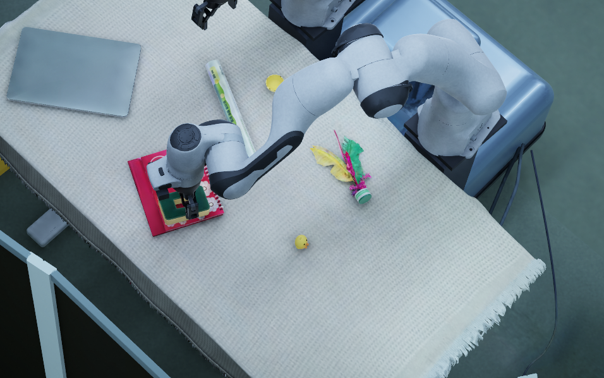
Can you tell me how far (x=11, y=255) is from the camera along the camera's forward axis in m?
3.212

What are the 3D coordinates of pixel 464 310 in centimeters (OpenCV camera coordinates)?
(39.3, 29.4, 427.5)

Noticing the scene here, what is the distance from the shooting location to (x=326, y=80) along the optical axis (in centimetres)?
385.8

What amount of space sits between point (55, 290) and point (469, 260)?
4.640 feet

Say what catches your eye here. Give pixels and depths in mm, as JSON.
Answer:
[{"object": "grey laptop", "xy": [76, 78], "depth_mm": 4456}, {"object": "colourful feather shuttlecock", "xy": [356, 149], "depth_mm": 4438}]

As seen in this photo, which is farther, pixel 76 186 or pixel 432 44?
pixel 76 186

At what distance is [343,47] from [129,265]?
31.78 inches

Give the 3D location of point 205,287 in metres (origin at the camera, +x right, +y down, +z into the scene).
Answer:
(-0.231, 0.237, 4.251)

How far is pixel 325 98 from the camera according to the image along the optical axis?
3.875 metres

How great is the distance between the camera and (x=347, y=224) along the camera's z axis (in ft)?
14.279

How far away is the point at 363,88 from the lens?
3.895 m

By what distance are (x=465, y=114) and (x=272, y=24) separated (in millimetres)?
613

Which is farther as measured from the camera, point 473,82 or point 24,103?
point 24,103

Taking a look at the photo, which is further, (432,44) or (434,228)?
(434,228)

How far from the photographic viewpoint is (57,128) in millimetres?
4409

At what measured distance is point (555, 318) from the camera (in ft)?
16.220

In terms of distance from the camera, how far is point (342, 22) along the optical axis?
15.347ft

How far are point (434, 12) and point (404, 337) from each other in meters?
0.898
